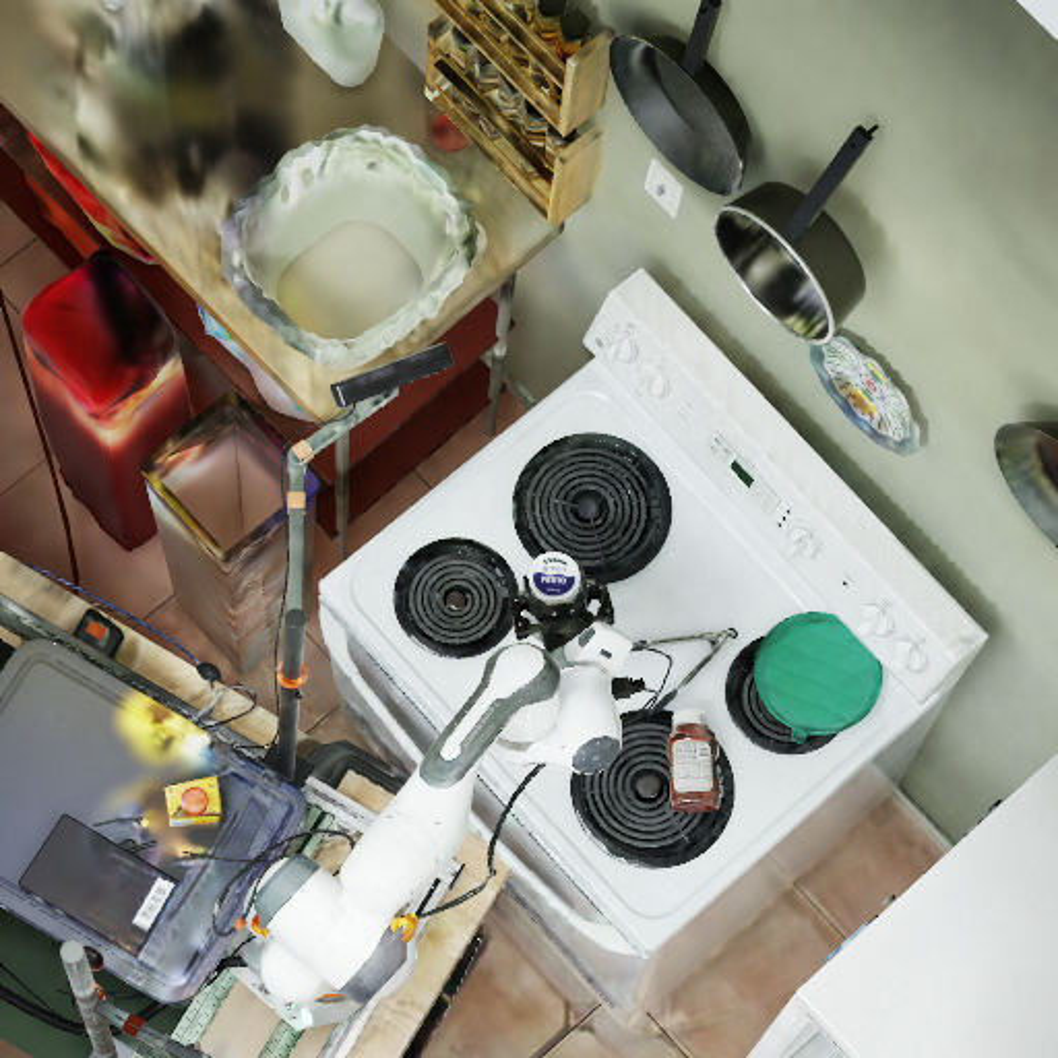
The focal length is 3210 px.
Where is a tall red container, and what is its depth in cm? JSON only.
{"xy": [83, 344], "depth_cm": 506.8}
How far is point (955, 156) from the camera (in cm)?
385.3
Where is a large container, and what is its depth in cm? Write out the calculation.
Pixel: (350, 292)
Edges: (264, 322), (437, 164)
Apparent size = √((437 - 264)² + (322 - 164)²) = 234 px
Actual size ≈ 36.4 cm
Depth = focal length · actual size / apparent size = 3210 · 36.4 / 234 = 499.3 cm
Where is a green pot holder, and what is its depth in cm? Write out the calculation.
Pixel: (794, 680)
Edges: (772, 628), (856, 723)
Apparent size = √((856 - 772)² + (723 - 628)²) = 127 px
Actual size ≈ 19.3 cm
Depth = focal length · actual size / apparent size = 3210 · 19.3 / 127 = 487.8 cm
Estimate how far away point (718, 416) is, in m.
4.760
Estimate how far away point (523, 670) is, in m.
4.236
